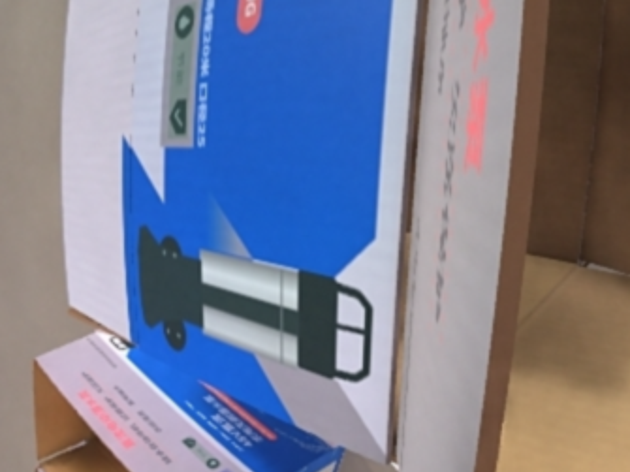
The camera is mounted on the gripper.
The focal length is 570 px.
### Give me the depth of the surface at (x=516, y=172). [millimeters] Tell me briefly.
It's about 73 mm away.

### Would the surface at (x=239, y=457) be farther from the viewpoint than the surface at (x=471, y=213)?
yep

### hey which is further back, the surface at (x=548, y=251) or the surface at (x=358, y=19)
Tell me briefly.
That would be the surface at (x=548, y=251).

